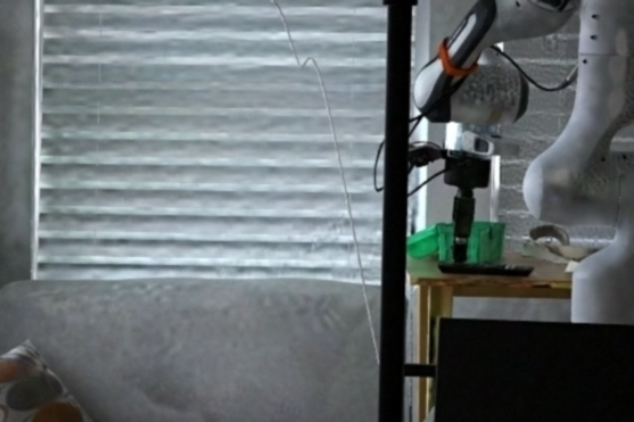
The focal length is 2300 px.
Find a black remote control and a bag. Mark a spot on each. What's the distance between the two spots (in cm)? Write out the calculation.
Black remote control: pixel (526, 272), depth: about 365.7 cm
Bag: pixel (560, 256), depth: about 391.3 cm
Gap in the image plane: about 8.9 cm
Depth gap = 391.3 - 365.7 = 25.6 cm
Straight-line distance = sqrt(gap in the image plane^2 + depth gap^2) = sqrt(8.9^2 + 25.6^2) = 27.1 cm
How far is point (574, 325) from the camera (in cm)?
260.0
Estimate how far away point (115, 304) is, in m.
5.079
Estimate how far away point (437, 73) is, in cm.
361.5
